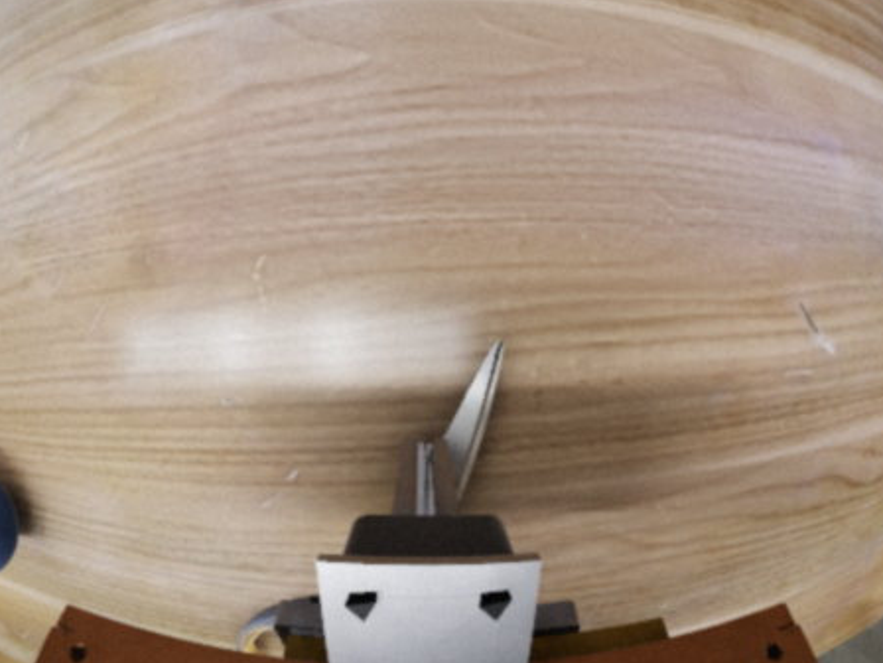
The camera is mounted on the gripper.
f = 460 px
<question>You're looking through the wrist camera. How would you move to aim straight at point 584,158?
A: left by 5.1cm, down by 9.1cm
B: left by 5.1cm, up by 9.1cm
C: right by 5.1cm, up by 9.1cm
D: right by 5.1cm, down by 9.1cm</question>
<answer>C</answer>
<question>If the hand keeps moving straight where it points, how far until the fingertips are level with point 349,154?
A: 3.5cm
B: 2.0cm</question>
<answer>A</answer>
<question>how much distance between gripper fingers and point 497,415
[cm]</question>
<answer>2.9cm</answer>
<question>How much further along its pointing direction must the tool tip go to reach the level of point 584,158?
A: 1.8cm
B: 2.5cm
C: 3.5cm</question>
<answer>C</answer>
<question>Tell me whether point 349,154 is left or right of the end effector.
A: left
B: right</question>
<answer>A</answer>
